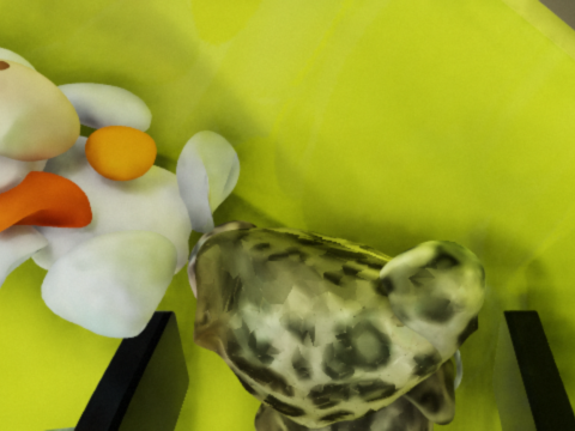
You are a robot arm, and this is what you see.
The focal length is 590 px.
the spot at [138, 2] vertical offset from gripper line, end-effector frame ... 6.6 centimetres up
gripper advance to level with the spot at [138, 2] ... 0.7 centimetres
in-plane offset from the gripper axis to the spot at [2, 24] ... 5.9 centimetres to the left, 6.1 centimetres up
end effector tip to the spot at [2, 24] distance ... 8.6 centimetres
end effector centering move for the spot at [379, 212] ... 0.8 centimetres to the right, 2.3 centimetres up
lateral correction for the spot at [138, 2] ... left
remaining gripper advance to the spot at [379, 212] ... 0.9 centimetres
